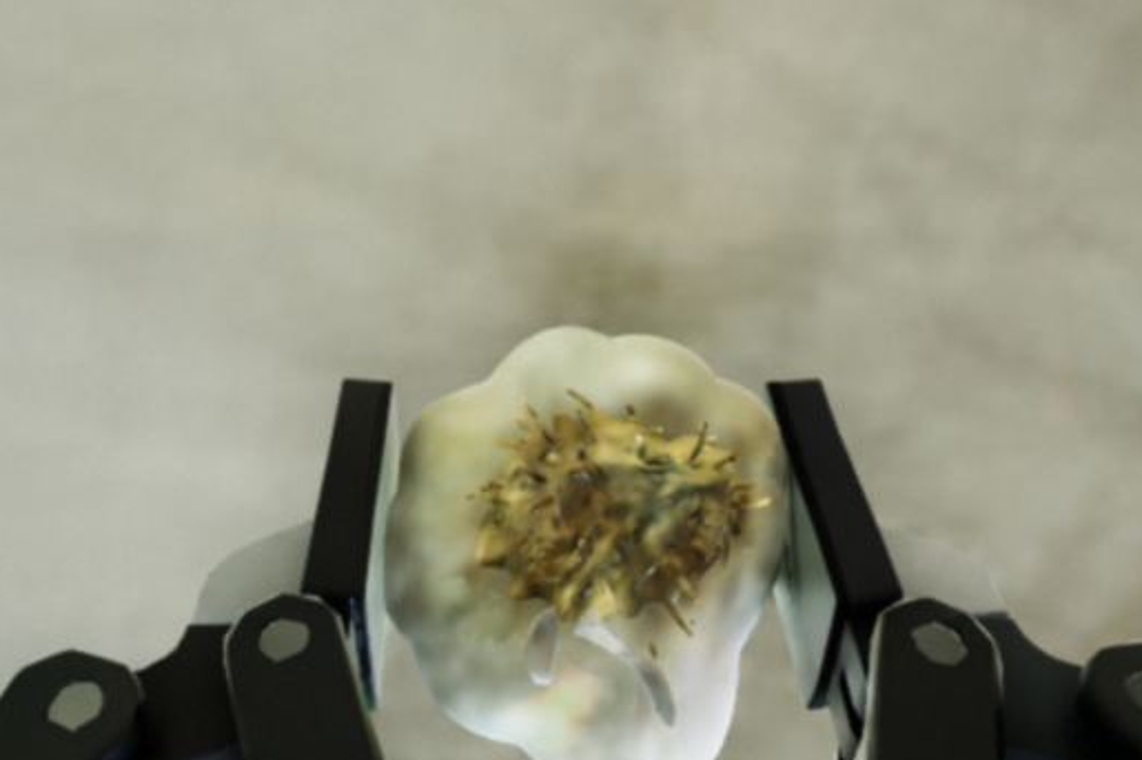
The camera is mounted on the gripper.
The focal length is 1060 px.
estimated depth of the white garlic bulb = 11.5 cm.
required jaw opening for the white garlic bulb = 4.6 cm.
